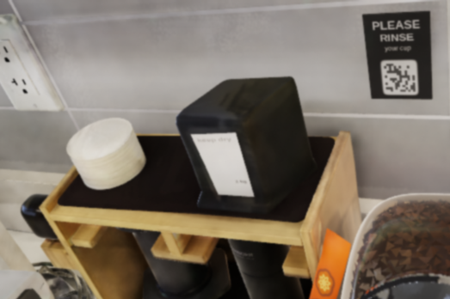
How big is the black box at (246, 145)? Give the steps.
Actual size ≈ 10.5 cm
Opposite edges: (229, 79), (264, 213)
Size in pixels = √((264 − 229)² + (213 − 79)²) = 138 px
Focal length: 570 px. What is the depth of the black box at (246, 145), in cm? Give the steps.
Distance from the camera = focal length × actual size / size in pixels = 570 × 10.5 / 138 = 43.4 cm
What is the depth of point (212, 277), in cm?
60.5
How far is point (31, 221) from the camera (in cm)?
54.2
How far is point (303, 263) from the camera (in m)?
0.444
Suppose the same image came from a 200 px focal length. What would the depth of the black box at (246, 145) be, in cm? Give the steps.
Distance from the camera = focal length × actual size / size in pixels = 200 × 10.5 / 138 = 15.2 cm
